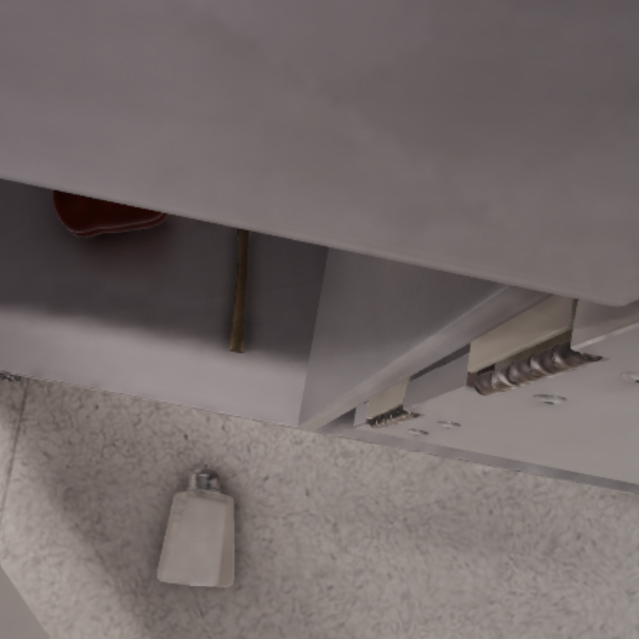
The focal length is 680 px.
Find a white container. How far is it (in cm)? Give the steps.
Location: (190, 536)
Edges: (195, 585), (200, 469)
Span in the image = sqrt((200 - 195)^2 + (585 - 469)^2) = 116 px
Real span: about 7.5 cm
Depth = focal length * real span / span in the image = 680 * 7.5 / 116 = 44.0 cm
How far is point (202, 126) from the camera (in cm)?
6.8
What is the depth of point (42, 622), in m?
0.454
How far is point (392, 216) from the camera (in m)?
0.080
